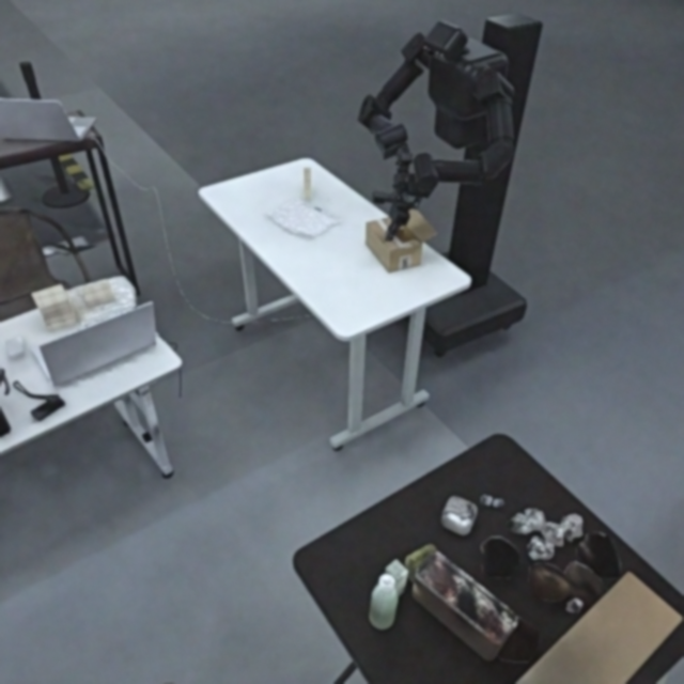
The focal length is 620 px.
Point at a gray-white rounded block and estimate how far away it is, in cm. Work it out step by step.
Location: (462, 521)
Opposite edges: (452, 530), (465, 500)
Size in pixels = √((465 - 452)² + (530 - 500)²) = 33 px
Physical size ≈ 8.7 cm
Depth = focal length · physical size / size in pixels = 620 · 8.7 / 33 = 163.5 cm
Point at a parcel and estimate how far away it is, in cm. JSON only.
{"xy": [96, 297], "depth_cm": 228.4}
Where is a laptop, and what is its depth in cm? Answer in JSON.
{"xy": [50, 123], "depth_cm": 267.9}
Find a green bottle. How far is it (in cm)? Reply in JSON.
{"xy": [384, 613], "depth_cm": 137.0}
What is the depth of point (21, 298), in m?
2.79
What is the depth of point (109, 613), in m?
2.17
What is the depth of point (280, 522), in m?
2.45
